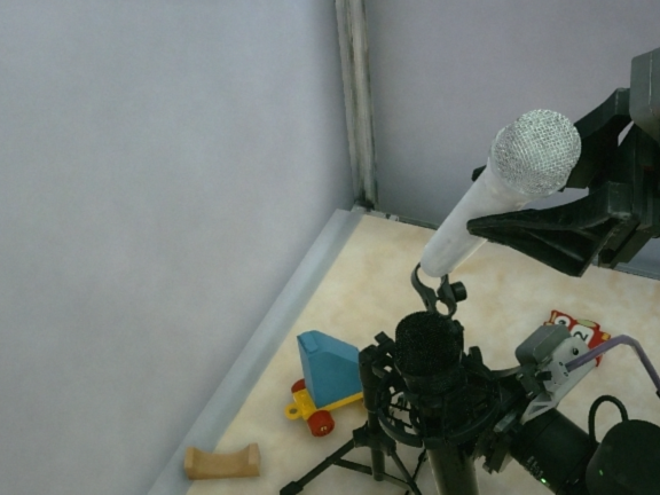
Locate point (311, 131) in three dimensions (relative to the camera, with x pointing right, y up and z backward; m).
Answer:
(-0.024, 0.145, -1.032)

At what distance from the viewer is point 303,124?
100.6 centimetres

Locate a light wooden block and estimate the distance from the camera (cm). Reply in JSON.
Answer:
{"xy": [197, 460], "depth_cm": 86.0}

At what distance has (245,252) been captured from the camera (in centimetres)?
94.3

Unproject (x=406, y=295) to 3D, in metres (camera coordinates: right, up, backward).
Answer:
(0.094, -0.059, -1.034)

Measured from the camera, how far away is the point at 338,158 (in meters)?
1.134

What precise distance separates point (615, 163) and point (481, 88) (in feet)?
1.710

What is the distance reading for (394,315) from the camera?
101.0cm

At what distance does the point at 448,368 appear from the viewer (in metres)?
0.615

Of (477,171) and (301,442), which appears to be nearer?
(477,171)

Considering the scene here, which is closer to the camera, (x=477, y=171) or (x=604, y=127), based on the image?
(x=604, y=127)

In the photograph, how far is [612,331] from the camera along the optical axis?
963 mm

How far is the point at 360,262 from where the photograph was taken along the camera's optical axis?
1.083m

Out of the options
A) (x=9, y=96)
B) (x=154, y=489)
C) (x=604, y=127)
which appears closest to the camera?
(x=604, y=127)

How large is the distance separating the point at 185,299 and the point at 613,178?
1.529 ft

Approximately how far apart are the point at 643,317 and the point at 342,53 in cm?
47.8

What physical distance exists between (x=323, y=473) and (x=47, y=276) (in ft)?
1.221

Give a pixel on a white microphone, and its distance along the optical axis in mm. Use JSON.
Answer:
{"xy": [542, 144], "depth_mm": 478}

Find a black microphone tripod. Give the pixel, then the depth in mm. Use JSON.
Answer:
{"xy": [372, 383], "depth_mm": 723}

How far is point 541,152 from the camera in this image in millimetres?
477
